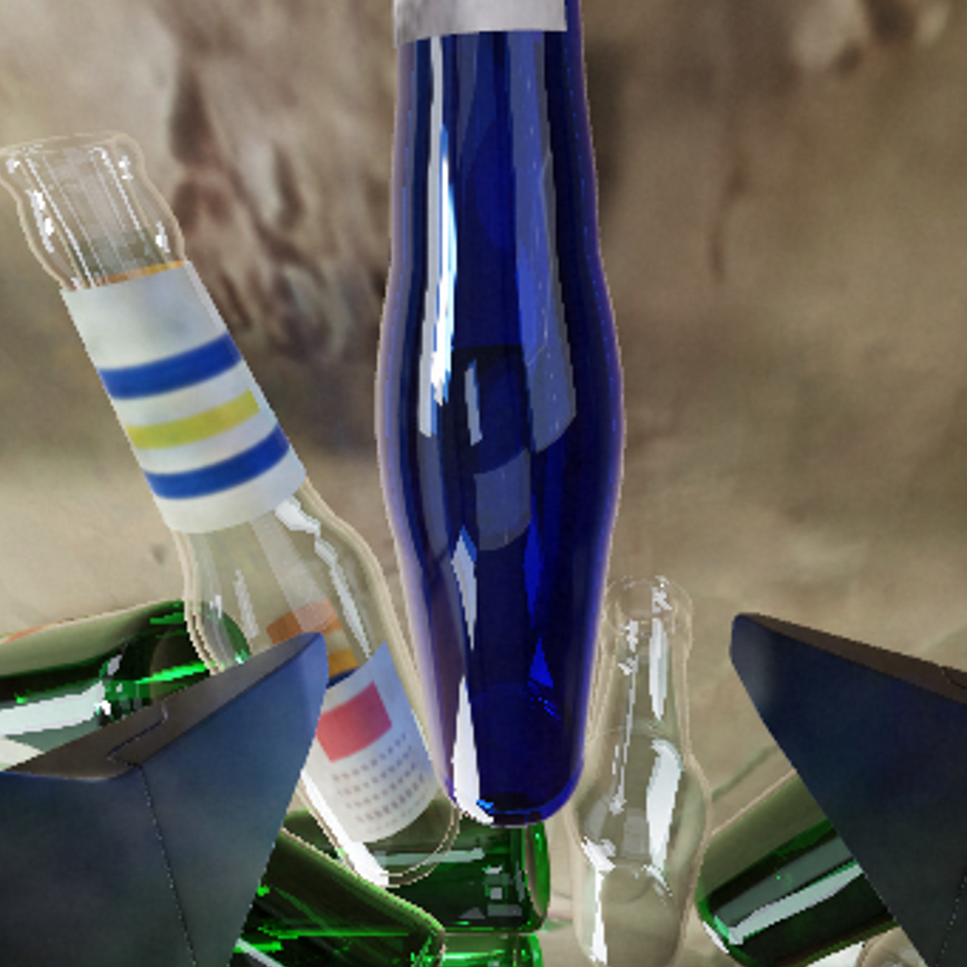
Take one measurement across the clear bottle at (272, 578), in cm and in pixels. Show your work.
Physical size ≈ 26.1 cm
Endpoints: (53, 139), (422, 877)
Size in pixels = √((422 − 53)² + (877 − 139)²) = 825 px
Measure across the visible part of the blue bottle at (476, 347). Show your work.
Physical size ≈ 4.9 cm
Endpoints: (379, 347), (617, 347)
Size in pixels = 617 − 379 = 238 px
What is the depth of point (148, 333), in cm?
11.5
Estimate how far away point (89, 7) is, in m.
0.117
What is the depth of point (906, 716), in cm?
6.9
